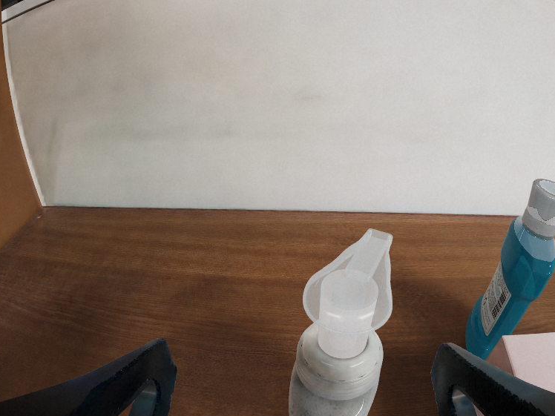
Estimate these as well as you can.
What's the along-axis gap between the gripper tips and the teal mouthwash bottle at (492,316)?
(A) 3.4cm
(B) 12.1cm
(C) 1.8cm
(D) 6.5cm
(B) 12.1cm
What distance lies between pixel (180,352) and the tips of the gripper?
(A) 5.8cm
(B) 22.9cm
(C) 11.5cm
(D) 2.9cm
(B) 22.9cm
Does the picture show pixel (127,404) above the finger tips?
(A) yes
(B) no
(B) no
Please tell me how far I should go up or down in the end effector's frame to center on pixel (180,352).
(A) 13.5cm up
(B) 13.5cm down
(B) 13.5cm down
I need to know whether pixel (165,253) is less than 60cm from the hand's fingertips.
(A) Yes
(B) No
(A) Yes
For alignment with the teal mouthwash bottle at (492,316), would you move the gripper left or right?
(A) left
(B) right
(B) right
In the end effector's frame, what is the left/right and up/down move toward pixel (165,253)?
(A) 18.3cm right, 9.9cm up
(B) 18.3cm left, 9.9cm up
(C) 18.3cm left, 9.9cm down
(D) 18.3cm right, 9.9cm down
(C) 18.3cm left, 9.9cm down
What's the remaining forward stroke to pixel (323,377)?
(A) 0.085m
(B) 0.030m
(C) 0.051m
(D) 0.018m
(B) 0.030m
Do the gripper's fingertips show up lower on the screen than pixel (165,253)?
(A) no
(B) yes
(B) yes
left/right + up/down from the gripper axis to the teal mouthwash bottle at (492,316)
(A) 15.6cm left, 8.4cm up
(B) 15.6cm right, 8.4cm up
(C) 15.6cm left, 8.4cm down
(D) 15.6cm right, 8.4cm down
(D) 15.6cm right, 8.4cm down
